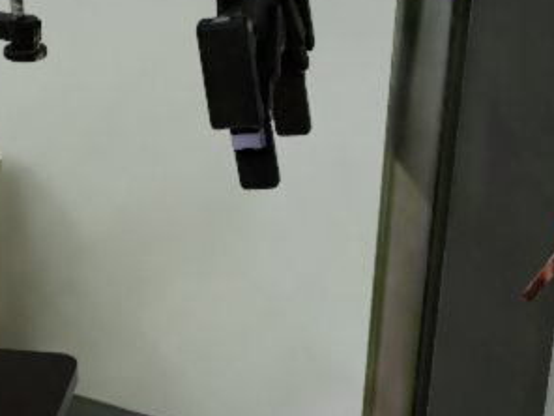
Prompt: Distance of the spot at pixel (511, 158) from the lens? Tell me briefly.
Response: Somewhere near 3.8 ft.

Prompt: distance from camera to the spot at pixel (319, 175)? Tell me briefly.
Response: Around 7.5 ft.

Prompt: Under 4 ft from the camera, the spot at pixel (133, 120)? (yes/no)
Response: no

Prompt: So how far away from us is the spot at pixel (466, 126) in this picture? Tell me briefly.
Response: Close to 3.8 ft.

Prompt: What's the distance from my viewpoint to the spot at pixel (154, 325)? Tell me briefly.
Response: It's about 8.4 ft away.

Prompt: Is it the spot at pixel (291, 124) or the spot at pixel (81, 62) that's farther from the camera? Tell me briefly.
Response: The spot at pixel (81, 62) is deeper.

